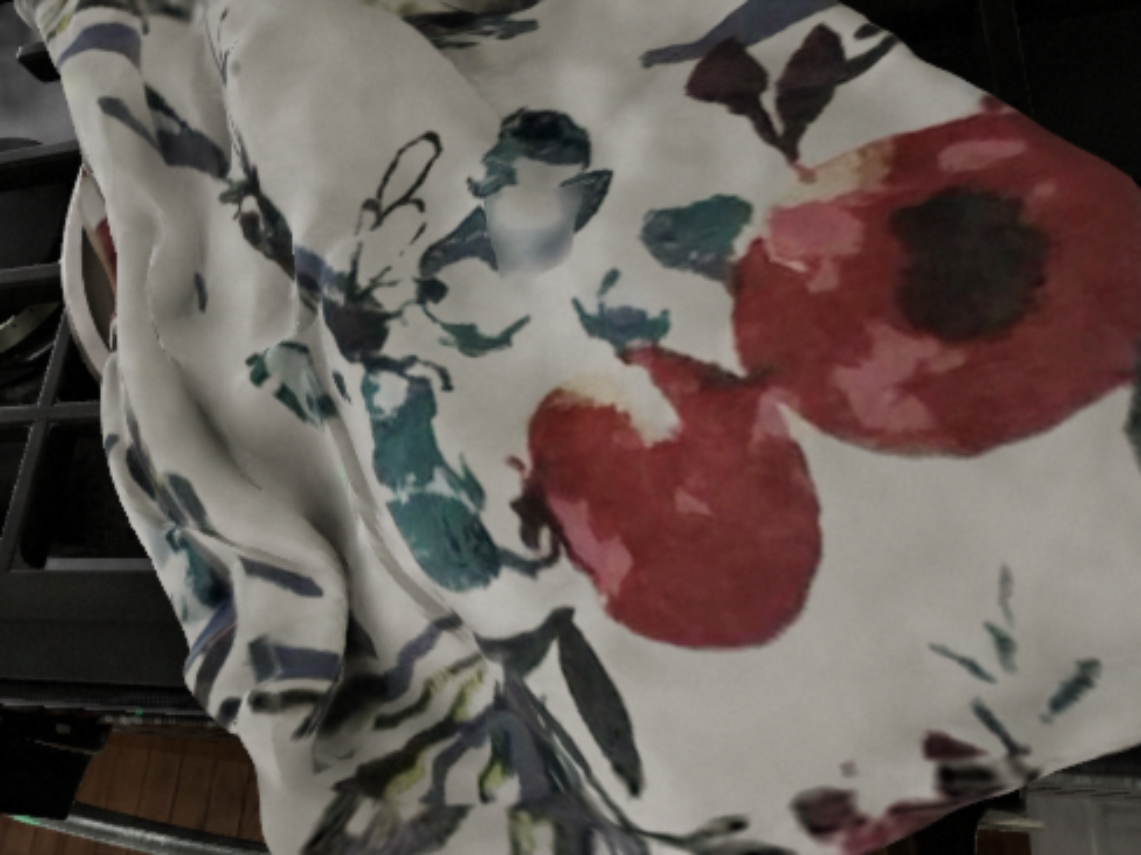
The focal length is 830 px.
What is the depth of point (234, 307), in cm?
17.7
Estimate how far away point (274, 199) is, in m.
0.173
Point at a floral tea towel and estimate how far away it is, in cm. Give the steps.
Location: (632, 349)
Edges: (107, 464), (1040, 124)
Span in pixels = √((1040 − 107)² + (464 − 124)²) = 993 px
True span ≈ 17.4 cm
Depth = focal length × true span ÷ span in pixels = 830 × 17.4 ÷ 993 = 14.5 cm
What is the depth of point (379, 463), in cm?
15.4
